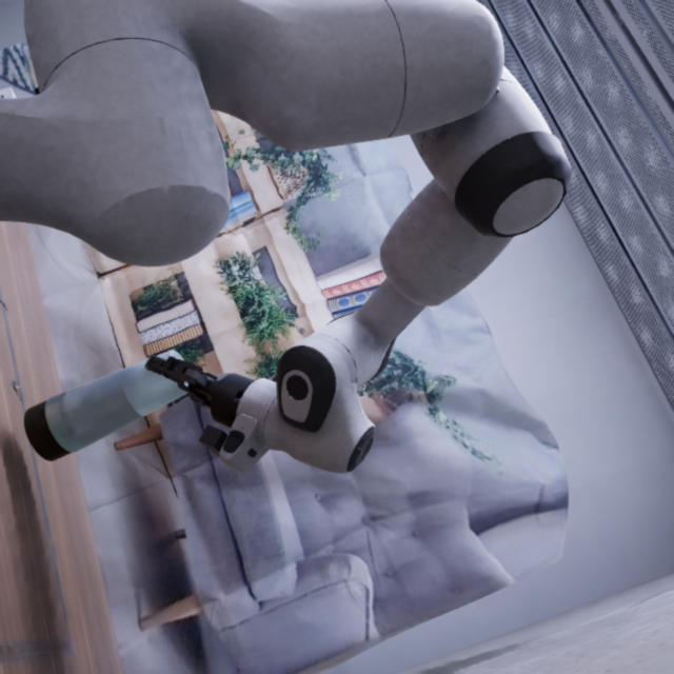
[request] Please report the distance between the lens and the tall container seen at x=110, y=414. Tell me briefly.
[reply] Looks like 1.08 meters.
[request] Camera-to-spot at x=275, y=122 range? Tell me briefly.
[reply] Approximately 0.55 meters.
[request] Is the spot at x=288, y=190 located more distant from the camera compared to the spot at x=452, y=280? Return a boolean.
[reply] True
[request] distance from camera to the spot at x=470, y=457? Tell me briefly.
[reply] 1.49 meters, roughly.
[request] Let me know the depth of the spot at x=537, y=573. Tell me briefly.
[reply] Roughly 2.09 meters.
[request] Does the gap between the lens and the spot at x=63, y=656 exceed 0.8 meters? Return a boolean.
[reply] True
[request] Give the depth of the spot at x=311, y=248 relative to the camera. Tell me briefly.
[reply] It's roughly 1.65 meters from the lens.
